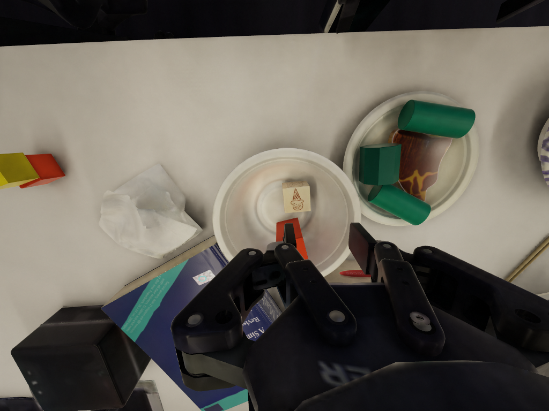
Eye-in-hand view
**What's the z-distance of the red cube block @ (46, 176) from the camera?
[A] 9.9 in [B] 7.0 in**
[A] 9.9 in

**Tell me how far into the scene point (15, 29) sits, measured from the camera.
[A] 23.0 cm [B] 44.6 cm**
[B] 44.6 cm

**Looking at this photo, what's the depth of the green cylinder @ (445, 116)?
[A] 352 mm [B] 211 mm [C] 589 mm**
[B] 211 mm

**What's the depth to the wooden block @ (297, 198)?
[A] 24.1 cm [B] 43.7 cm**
[A] 24.1 cm

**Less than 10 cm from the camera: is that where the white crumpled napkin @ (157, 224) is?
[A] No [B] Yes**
[A] No

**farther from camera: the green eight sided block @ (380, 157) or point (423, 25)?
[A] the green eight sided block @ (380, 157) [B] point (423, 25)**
[B] point (423, 25)

